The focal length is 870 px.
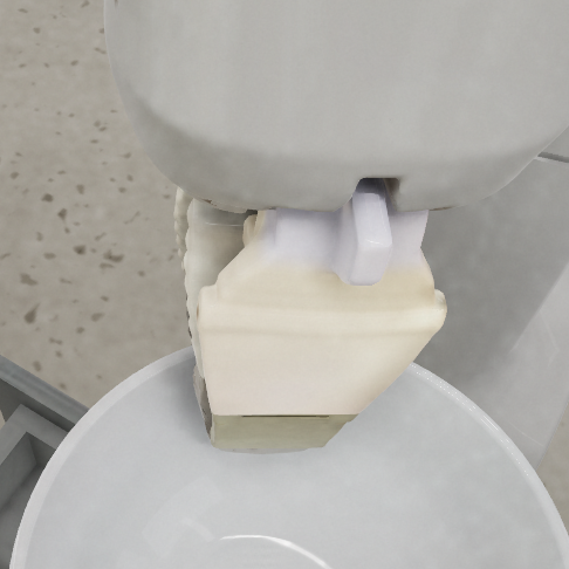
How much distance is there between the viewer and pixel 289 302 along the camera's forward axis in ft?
0.503

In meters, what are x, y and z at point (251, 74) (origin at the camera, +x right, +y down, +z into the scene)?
(-0.004, -0.027, 0.114)

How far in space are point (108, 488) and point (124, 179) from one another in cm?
129.5

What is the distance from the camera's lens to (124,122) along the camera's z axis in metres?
1.543

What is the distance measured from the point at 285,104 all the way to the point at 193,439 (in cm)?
14.3

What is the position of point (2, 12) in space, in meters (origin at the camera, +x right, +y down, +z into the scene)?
(-0.536, -0.518, 1.649)

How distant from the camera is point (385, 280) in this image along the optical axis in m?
0.151

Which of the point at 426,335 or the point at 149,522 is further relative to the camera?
the point at 149,522

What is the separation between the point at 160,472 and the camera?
0.239 m

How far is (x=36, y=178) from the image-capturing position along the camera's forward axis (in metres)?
1.453

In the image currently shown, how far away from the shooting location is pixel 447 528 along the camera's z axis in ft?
0.781

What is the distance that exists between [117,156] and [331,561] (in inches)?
51.89

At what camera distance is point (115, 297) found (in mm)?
1350

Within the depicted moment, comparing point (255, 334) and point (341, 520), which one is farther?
point (341, 520)

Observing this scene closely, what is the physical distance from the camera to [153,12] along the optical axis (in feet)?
0.379

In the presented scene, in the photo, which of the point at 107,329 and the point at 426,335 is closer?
the point at 426,335

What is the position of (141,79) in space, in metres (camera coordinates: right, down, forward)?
(-0.020, -0.029, 0.124)

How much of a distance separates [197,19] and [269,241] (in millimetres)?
44

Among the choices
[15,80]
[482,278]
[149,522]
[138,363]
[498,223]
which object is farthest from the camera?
[15,80]

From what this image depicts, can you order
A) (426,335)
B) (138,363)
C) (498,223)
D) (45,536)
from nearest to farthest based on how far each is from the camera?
(426,335), (45,536), (498,223), (138,363)

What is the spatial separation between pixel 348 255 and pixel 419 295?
0.090 ft

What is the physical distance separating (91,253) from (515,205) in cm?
82.5

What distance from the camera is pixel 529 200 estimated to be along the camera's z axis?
0.721 m
